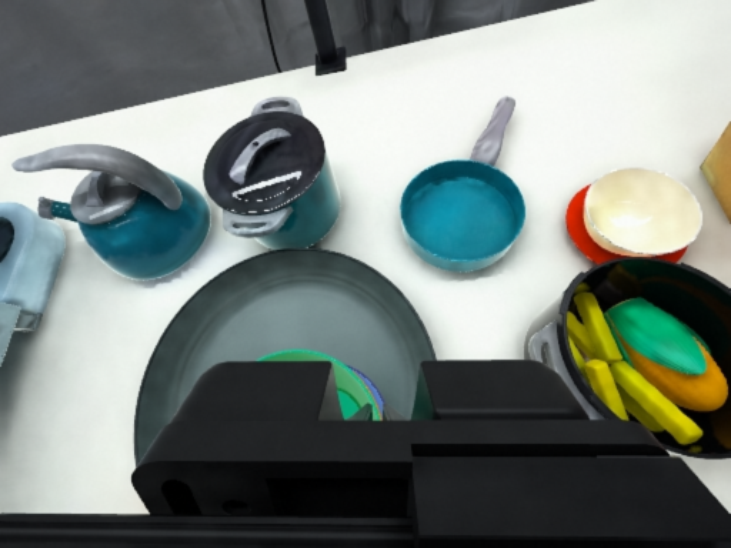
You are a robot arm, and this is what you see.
Query: Which one's nearer, the teal kettle at [144, 246] or the toy fry at [683, 424]?
1. the toy fry
2. the teal kettle
Result: 1
Query: Not the pixel distance, the real one: how far is the teal pot at [301, 213] from the cream bowl at [658, 220]?
1. 31 centimetres
2. 22 centimetres
Result: 1
Query: How much distance separates the camera from the cream bowl at [658, 220]?
1. 16 centimetres
2. 28 centimetres
3. 52 centimetres
Result: 2
Query: closer one? the teal pot at [301, 213] / the teal frying pan at [456, 200]
1. the teal frying pan
2. the teal pot
Result: 2
Query: What is the direct line distance between the teal kettle at [144, 246] and the teal frying pan at [456, 200]?
1. 31 centimetres
2. 17 centimetres
Result: 1
Query: I want the one farther from the camera, the surface at [706, 102] or the surface at [106, 525].
1. the surface at [706, 102]
2. the surface at [106, 525]
Result: 1
Query: How far is the surface at [213, 234] from me, looking through this camera?
1. 83 centimetres
2. 36 centimetres
3. 55 centimetres
Result: 2
